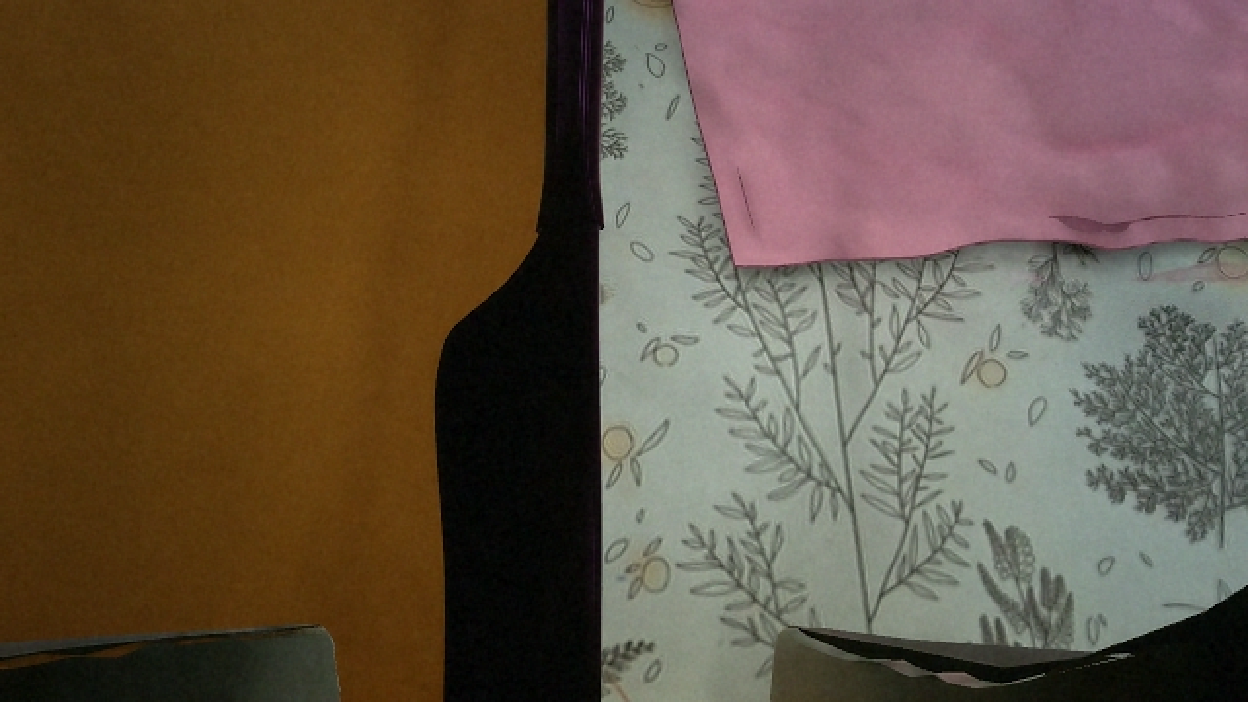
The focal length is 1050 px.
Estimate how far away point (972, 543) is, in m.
0.251
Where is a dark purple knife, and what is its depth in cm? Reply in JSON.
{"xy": [507, 546], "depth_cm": 10.8}
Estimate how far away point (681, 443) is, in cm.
26.2
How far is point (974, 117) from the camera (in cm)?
29.1
